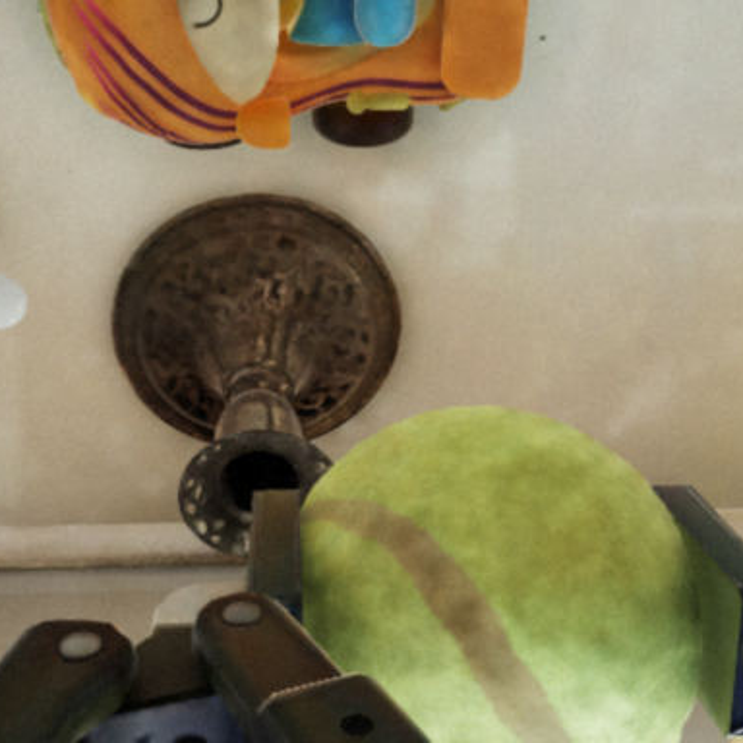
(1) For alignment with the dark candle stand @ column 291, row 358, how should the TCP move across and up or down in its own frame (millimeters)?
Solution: left 28; down 11
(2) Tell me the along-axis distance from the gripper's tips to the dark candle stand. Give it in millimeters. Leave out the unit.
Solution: 138
